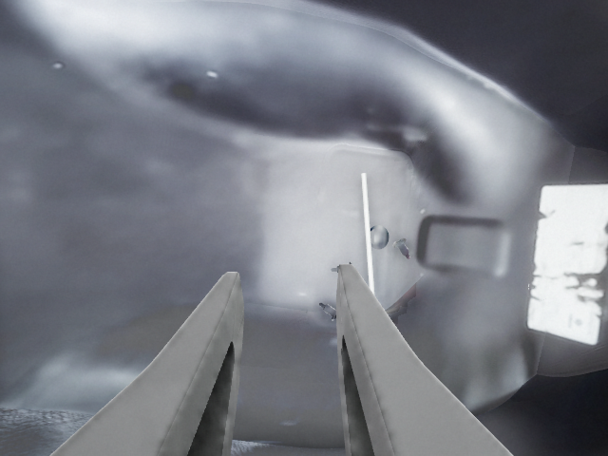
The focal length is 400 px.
pixel (235, 318) range from camera: 8.4 centimeters
larger camera distance pixel (346, 430) or pixel (94, 427): pixel (346, 430)
camera range to pixel (477, 435): 4.3 centimeters
depth of pixel (205, 439): 7.6 centimeters
depth of pixel (222, 455): 7.6 centimeters
